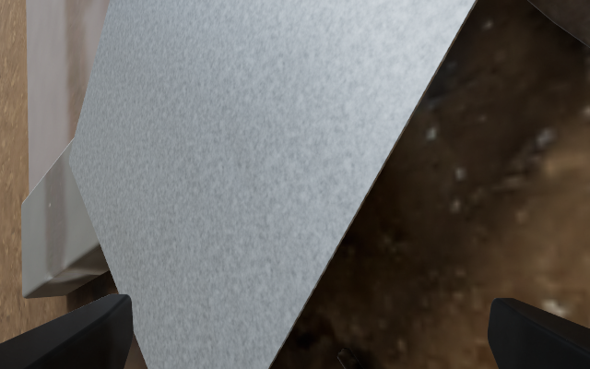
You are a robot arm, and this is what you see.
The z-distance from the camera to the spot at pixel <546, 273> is 0.183 m.
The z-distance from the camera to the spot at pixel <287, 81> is 0.221 m.
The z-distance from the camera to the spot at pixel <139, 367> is 0.444 m.
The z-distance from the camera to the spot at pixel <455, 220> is 0.213 m.
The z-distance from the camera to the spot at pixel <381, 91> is 0.179 m.
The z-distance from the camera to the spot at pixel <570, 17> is 0.157 m.
